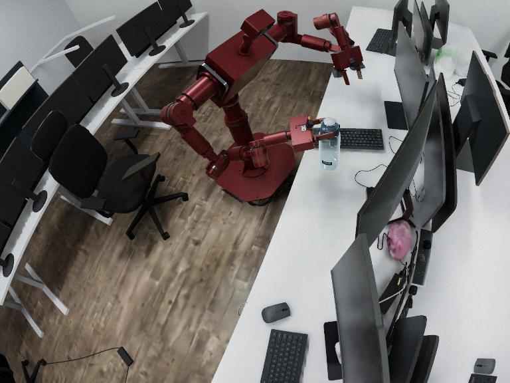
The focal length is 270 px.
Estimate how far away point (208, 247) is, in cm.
196.7
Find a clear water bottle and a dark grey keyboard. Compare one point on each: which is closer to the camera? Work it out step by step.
Clear water bottle: pixel (332, 155), depth ~ 101.3 cm
Dark grey keyboard: pixel (364, 139), depth ~ 119.7 cm
Depths: 101.3 < 119.7
Closer: clear water bottle
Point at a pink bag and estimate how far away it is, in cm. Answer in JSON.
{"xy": [403, 238], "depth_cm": 90.5}
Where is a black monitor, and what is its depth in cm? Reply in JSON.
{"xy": [411, 96], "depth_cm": 97.9}
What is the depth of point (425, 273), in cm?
82.2
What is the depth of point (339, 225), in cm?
103.8
